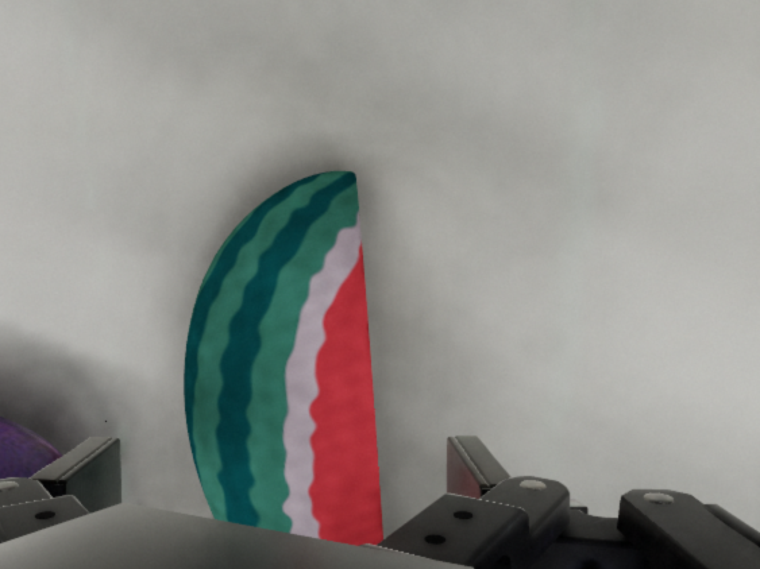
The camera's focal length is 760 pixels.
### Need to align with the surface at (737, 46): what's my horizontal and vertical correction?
11.4 centimeters right and 10.4 centimeters up in the end effector's frame.

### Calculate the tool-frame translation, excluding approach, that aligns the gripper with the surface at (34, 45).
The sideways and vertical offset from the gripper's axis to the surface at (34, 45) is 6.4 centimeters left and 10.4 centimeters up.

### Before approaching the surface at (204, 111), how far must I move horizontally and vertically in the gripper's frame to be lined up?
The sideways and vertical offset from the gripper's axis to the surface at (204, 111) is 2.2 centimeters left and 8.8 centimeters up.

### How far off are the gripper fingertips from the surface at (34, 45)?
My estimate: 12.4 centimeters.

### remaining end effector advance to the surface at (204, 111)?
Something like 2.4 centimeters.

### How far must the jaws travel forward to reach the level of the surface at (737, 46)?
2.1 centimeters.

